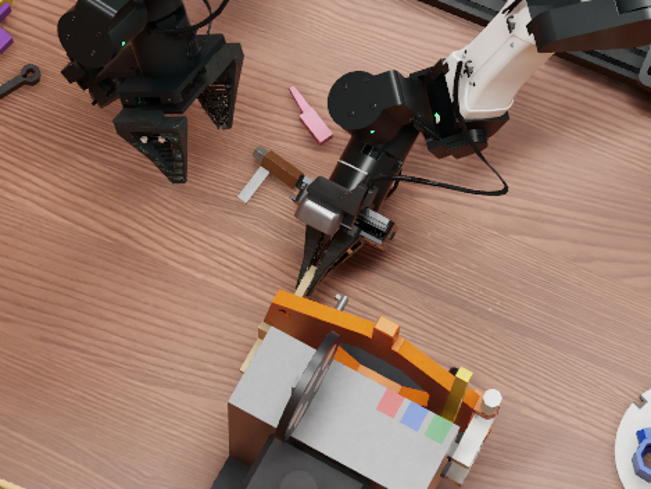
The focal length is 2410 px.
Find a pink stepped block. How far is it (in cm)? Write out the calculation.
Location: (311, 124)
Edges: (291, 95), (327, 141)
Size in pixels = sqrt((327 - 291)**2 + (141 - 95)**2) = 58 px
Actual size ~ 6.3 cm
Depth = focal length * actual size / size in pixels = 2410 * 6.3 / 58 = 261.8 cm
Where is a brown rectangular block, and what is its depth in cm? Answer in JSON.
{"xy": [278, 167], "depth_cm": 240.8}
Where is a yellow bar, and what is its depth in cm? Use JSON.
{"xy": [460, 384], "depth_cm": 207.5}
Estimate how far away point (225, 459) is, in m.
2.329
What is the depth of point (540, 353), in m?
2.381
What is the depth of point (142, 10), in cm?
210.2
